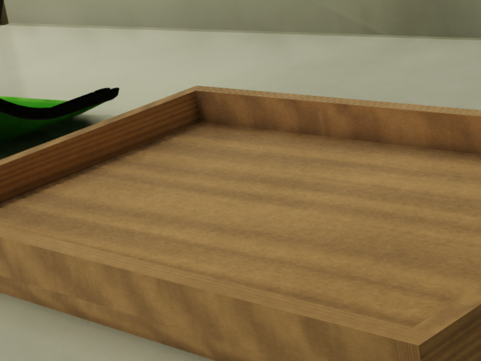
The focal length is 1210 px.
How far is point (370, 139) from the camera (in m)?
0.554
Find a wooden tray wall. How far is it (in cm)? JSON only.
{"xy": [201, 302], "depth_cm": 38.1}
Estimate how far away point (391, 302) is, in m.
0.388
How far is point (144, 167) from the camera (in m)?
0.573
